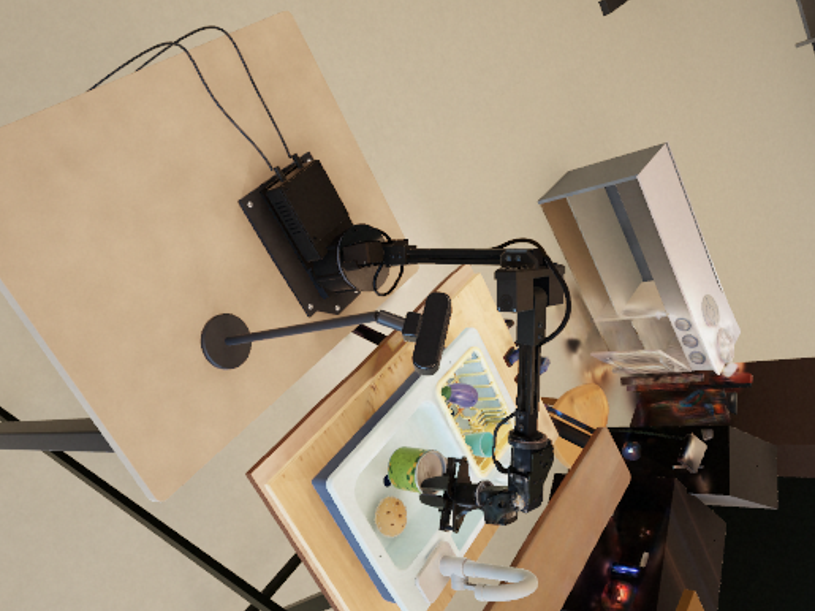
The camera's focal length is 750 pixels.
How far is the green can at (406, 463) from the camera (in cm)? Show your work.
Actual size: about 6.4 cm
Opposite edges: (402, 490), (409, 446)
Size in the image = sqrt((409 - 402)^2 + (490 - 446)^2) = 45 px
Depth = focal length * actual size / size in the image = 750 * 6.4 / 45 = 106.7 cm
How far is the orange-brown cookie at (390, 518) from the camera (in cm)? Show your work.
Actual size: about 5.8 cm
Opposite edges: (390, 495), (390, 536)
Size in the image = 536 - 495 = 41 px
Depth = focal length * actual size / size in the image = 750 * 5.8 / 41 = 106.1 cm
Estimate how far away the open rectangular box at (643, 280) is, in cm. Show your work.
Actual size: about 85.4 cm
Opposite edges: (603, 161), (675, 371)
Size in the image = sqrt((675 - 603)^2 + (371 - 161)^2) = 222 px
Depth = focal length * actual size / size in the image = 750 * 85.4 / 222 = 288.5 cm
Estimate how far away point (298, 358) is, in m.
1.101
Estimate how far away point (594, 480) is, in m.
1.409
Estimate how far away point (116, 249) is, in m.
0.925
